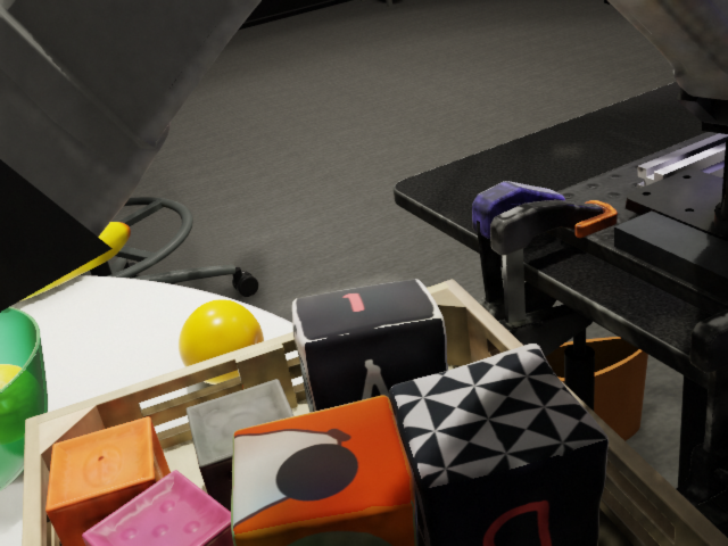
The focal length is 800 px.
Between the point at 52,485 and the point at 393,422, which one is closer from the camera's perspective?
the point at 393,422

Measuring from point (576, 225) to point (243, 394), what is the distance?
0.901 ft

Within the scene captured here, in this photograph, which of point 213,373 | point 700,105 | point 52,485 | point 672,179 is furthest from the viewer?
point 672,179

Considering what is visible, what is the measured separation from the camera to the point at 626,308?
0.515 meters

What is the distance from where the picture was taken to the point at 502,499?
336mm

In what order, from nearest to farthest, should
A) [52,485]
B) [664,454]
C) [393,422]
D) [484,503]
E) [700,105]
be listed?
[484,503]
[393,422]
[52,485]
[700,105]
[664,454]

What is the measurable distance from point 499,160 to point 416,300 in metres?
0.348

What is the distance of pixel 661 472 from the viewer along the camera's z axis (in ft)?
4.600

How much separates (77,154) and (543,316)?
1.582ft

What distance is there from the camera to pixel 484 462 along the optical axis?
1.103ft

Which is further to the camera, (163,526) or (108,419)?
(108,419)

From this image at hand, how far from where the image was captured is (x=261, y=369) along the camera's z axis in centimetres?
49.5

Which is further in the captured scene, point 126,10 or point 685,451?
point 685,451

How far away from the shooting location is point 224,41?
0.192m

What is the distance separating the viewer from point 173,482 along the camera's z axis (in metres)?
0.396

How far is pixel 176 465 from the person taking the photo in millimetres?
485

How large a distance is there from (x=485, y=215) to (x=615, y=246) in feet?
0.306

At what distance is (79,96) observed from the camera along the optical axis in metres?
0.164

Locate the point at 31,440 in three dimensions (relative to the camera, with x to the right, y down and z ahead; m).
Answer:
(-0.188, 0.095, 0.451)

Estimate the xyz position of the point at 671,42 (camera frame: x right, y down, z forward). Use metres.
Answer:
(0.146, -0.109, 0.378)

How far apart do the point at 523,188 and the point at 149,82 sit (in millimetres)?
430

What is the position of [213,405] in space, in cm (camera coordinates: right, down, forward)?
(-8.4, 7.4, 44.6)

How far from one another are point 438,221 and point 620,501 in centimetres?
34.1
